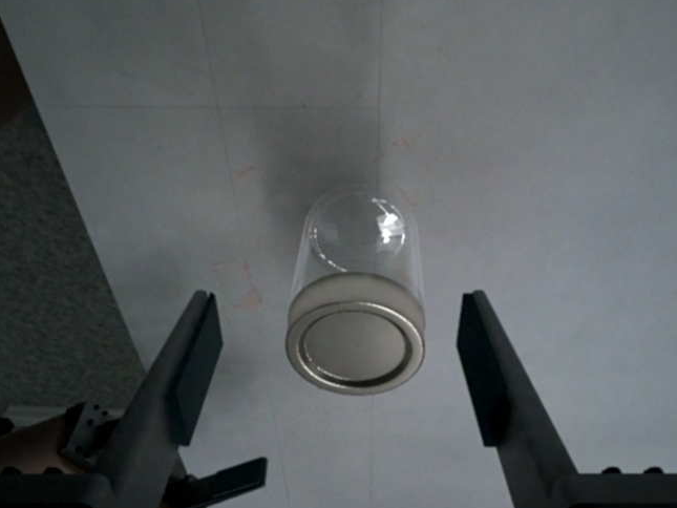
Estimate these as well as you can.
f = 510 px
How far into the scene is the silver metal jar lid at column 345, row 345, counting from the camera? No need to be exact. Don't use digits.
Answer:
Ten inches
Quick one: depth of pixel column 163, row 225? No need to be exact. Don't use digits.
Answer:
Fourteen inches
Tell me how far into the scene pixel column 122, row 357 sits, measured from the camera. No need to be exact. Don't use digits.
Answer:
Fifty-four inches
